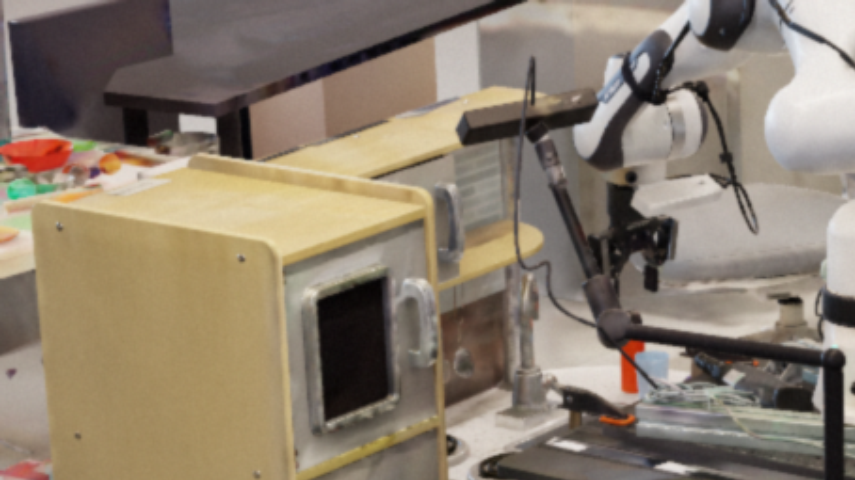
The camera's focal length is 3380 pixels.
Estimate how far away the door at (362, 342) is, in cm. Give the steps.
Actual size ≈ 23.9 cm
Edges: (356, 241), (369, 442)
Size in the image = sqrt((369 - 356)^2 + (442 - 241)^2) = 201 px
Depth = focal length * actual size / size in the image = 3380 * 23.9 / 201 = 401.9 cm
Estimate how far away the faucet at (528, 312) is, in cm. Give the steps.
Actual size ≈ 12.8 cm
Edges: (528, 273), (528, 368)
Size in the image = 368 - 273 = 95 px
Depth = focal length * actual size / size in the image = 3380 * 12.8 / 95 = 455.4 cm
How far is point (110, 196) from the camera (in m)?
4.035
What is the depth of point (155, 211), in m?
3.959
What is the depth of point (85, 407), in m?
3.993
